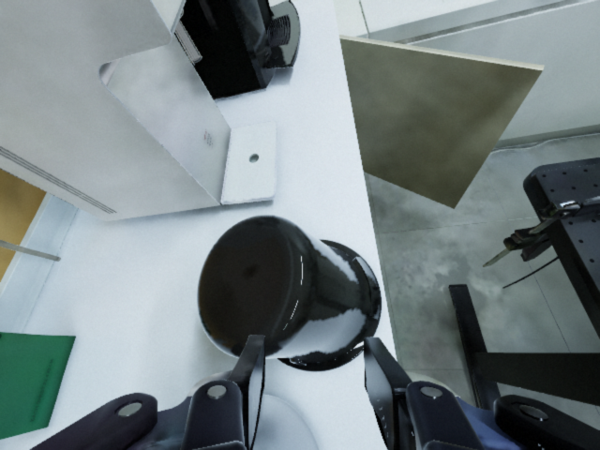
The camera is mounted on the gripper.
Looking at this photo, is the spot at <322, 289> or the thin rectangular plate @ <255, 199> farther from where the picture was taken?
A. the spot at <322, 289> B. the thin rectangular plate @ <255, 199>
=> B
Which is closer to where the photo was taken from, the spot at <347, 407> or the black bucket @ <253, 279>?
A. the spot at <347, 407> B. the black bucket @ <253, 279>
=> B
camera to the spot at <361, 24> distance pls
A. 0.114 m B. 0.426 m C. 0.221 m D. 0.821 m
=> D
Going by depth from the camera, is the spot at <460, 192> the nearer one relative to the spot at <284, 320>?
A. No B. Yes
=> A
